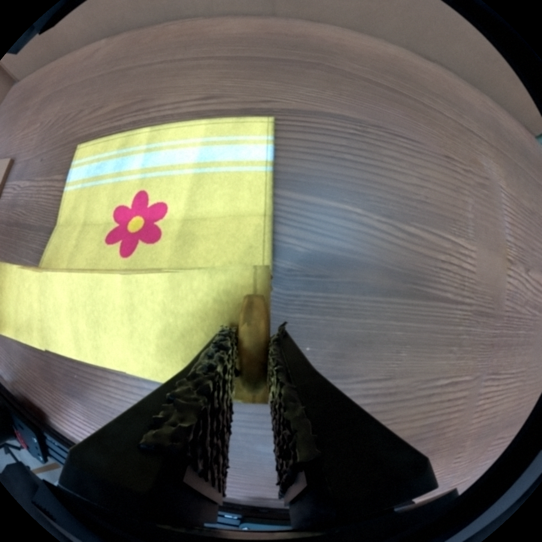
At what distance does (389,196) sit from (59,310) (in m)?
0.313

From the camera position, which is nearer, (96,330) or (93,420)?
(96,330)

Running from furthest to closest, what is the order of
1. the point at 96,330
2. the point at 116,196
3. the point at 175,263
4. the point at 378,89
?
the point at 378,89
the point at 116,196
the point at 175,263
the point at 96,330

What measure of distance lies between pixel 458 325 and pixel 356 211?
180 mm

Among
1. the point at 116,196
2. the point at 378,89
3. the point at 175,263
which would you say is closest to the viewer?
the point at 175,263

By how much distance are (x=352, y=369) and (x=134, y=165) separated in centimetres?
31.0

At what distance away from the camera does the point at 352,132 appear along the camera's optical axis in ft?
0.729

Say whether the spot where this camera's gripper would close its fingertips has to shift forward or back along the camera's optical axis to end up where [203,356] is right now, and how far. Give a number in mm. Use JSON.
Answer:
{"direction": "back", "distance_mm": 32}

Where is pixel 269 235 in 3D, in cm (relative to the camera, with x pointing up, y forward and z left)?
(3.0, 19.7, 0.1)

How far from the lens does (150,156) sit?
213 millimetres

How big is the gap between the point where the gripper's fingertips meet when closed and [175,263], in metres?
0.120

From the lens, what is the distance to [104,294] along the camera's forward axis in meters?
0.123

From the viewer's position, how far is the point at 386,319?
208 mm

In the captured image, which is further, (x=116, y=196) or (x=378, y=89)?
(x=378, y=89)

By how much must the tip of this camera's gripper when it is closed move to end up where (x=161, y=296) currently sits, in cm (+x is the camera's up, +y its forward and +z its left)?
(1.6, 2.1, 5.3)

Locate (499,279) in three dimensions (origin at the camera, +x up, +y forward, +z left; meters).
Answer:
(-0.011, 0.213, -0.309)

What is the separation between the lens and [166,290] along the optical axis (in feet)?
0.387

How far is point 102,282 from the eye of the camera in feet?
0.404

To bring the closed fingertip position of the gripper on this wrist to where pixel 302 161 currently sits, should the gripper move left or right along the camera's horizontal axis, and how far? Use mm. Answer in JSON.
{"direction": "right", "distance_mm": 39}

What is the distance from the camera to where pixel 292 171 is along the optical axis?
217mm

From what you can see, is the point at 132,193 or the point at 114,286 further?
the point at 132,193

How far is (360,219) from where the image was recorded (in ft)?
0.704

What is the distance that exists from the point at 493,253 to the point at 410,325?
6.84 inches

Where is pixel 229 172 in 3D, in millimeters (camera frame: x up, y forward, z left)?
(95, 212, 40)

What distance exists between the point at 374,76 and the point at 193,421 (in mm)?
395

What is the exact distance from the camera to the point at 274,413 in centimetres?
7.4

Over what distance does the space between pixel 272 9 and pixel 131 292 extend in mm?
484
